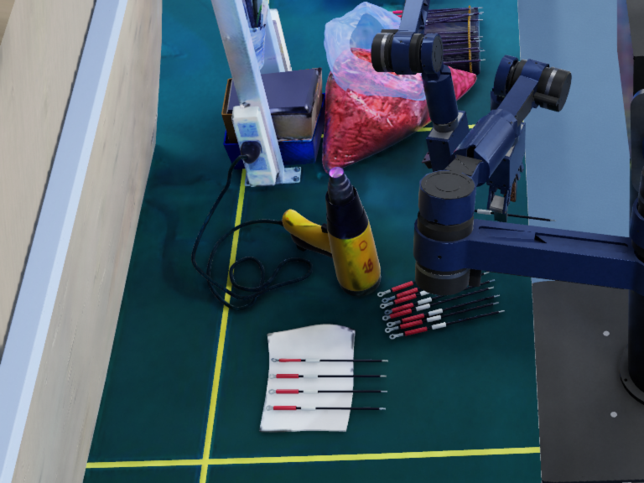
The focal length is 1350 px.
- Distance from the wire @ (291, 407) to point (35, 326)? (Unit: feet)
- 3.2 ft or so.
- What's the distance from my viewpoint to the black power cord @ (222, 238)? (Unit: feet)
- Depth: 8.4 ft.
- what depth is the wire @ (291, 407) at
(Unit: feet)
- I'd say 7.5 ft.
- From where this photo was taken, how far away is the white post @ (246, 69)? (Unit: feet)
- Approximately 8.0 ft.
